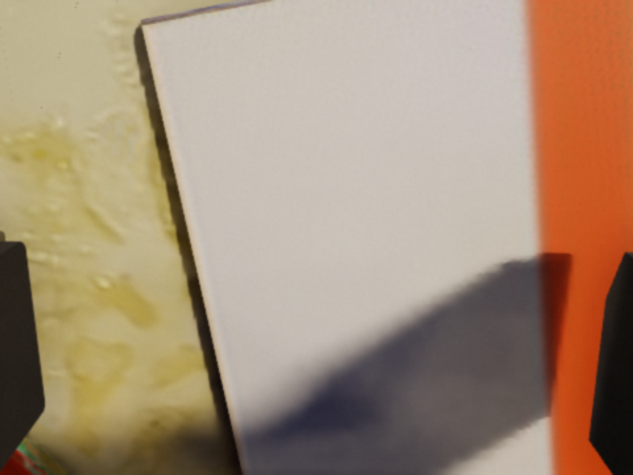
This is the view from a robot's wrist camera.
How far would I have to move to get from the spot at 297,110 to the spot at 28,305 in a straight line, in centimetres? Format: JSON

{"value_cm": 4}

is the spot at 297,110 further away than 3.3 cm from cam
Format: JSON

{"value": true}

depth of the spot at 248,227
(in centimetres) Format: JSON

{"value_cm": 8}

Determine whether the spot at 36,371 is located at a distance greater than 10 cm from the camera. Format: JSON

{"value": false}

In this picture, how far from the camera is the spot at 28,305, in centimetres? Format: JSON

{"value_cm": 7}

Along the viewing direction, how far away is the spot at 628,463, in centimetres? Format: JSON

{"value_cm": 7}

